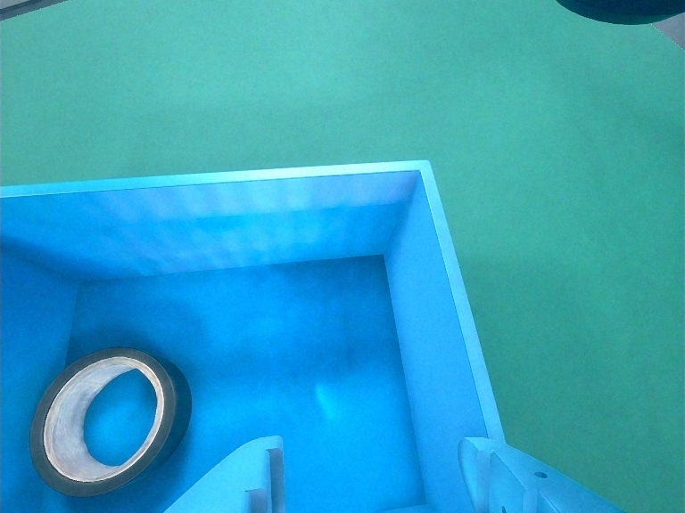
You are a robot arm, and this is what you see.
pixel x=552, y=71 depth from viewpoint:
0.248 m
pixel x=148, y=154 camera depth:
0.205 m
pixel x=526, y=289 observed depth:
0.185 m
camera proximity pixel x=129, y=183 vs pixel x=199, y=80:
pixel x=129, y=183
pixel x=586, y=475 camera distance:
0.153 m
pixel x=9, y=195 depth from viewpoint:
0.105 m
